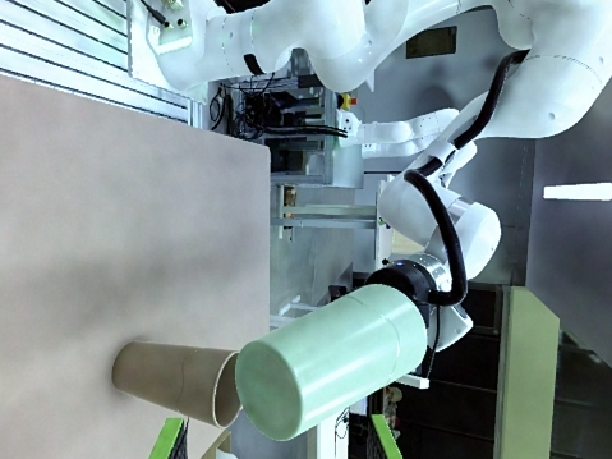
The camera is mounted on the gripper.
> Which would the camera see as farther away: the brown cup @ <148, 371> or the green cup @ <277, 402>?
The brown cup
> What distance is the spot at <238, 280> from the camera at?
About 80.3 cm
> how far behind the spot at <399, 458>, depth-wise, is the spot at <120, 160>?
About 32.7 cm
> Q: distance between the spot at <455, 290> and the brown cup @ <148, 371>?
About 37.8 cm
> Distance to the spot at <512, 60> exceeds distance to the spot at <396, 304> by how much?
About 24.0 cm
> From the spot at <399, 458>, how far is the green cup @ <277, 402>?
About 12.2 cm
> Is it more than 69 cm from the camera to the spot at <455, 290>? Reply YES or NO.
NO
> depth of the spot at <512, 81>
About 56.1 cm
